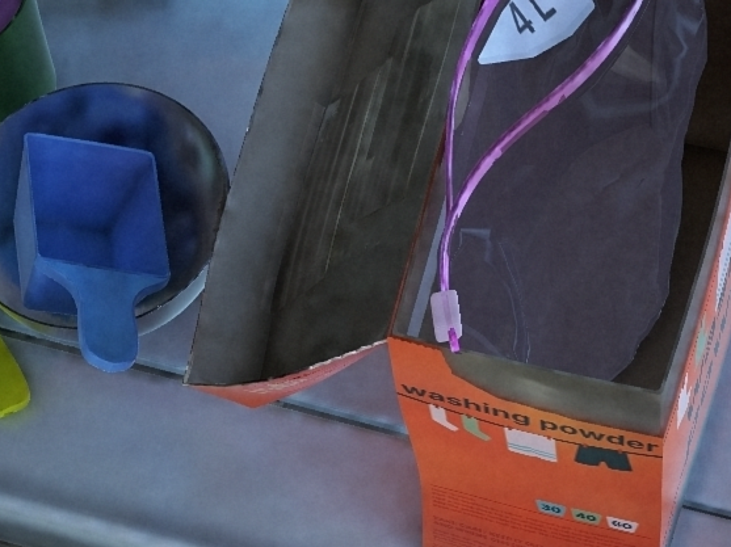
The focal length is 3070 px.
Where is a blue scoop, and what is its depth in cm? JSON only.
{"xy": [74, 259], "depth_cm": 136.8}
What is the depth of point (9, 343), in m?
1.37
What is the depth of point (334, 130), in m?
1.23
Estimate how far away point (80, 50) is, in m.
1.44
